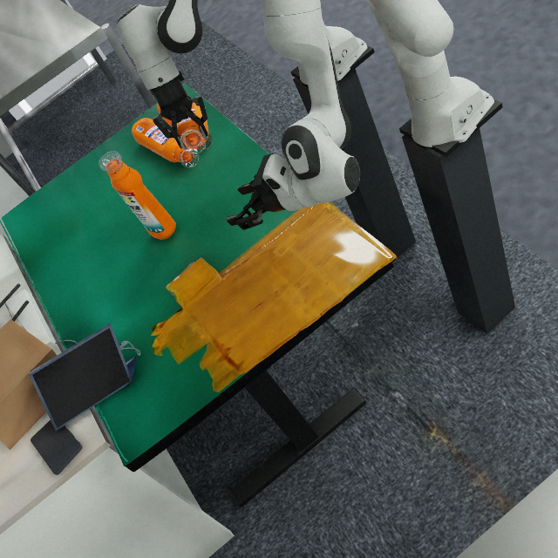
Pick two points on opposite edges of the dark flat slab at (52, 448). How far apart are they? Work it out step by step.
Real size ≈ 9.0 cm
Endpoints: (41, 457), (71, 433)
Size in the image = √((71 − 41)² + (457 − 433)²) = 38 px
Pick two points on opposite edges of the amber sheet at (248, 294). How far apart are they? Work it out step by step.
Real size ≈ 57.8 cm
Endpoints: (170, 353), (351, 218)
Size in the image = √((351 − 170)² + (353 − 218)²) = 226 px
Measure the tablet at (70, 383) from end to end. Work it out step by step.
Real size ≈ 22.9 cm
Endpoints: (41, 401), (121, 353)
Size in the image = √((121 − 41)² + (401 − 353)²) = 93 px
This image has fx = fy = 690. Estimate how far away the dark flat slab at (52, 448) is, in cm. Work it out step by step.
Depth = focal length × real size / size in the image = 690 × 9.0 / 38 = 163.4 cm
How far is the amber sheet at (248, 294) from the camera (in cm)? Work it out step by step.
Depth = focal length × real size / size in the image = 690 × 57.8 / 226 = 176.5 cm
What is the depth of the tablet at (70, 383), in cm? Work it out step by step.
Depth = focal length × real size / size in the image = 690 × 22.9 / 93 = 169.9 cm
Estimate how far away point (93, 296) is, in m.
1.971
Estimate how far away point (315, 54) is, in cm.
132.9
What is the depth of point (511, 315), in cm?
237.4
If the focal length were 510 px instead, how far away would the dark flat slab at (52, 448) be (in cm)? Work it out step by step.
Depth = focal length × real size / size in the image = 510 × 9.0 / 38 = 120.8 cm
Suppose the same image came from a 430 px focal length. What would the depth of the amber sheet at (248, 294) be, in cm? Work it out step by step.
Depth = focal length × real size / size in the image = 430 × 57.8 / 226 = 110.0 cm
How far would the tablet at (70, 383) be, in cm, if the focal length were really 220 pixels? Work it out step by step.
Depth = focal length × real size / size in the image = 220 × 22.9 / 93 = 54.2 cm
